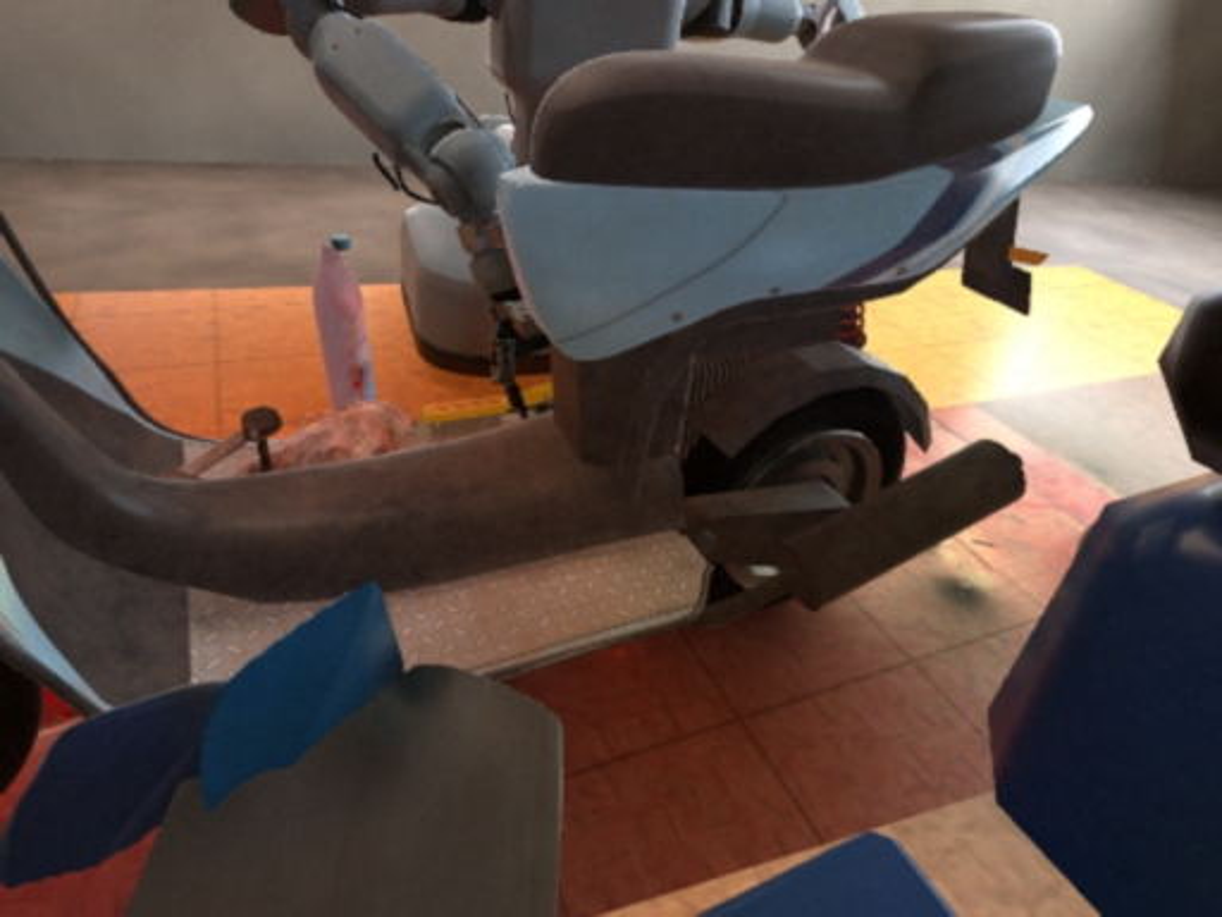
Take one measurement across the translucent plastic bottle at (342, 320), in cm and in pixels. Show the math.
Real size: about 8.1 cm
Edges: (317, 325), (364, 316)
Size in the image = sqrt((364 - 317)^2 + (325 - 316)^2) = 48 px
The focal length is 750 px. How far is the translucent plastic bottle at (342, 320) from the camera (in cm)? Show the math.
Distance = focal length * real size / size in the image = 750 * 8.1 / 48 = 126.6 cm
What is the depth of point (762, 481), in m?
0.94
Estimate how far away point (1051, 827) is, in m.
0.40
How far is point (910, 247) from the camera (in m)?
0.71
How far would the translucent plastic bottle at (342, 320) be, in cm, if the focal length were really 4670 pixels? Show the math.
Distance = focal length * real size / size in the image = 4670 * 8.1 / 48 = 788.1 cm
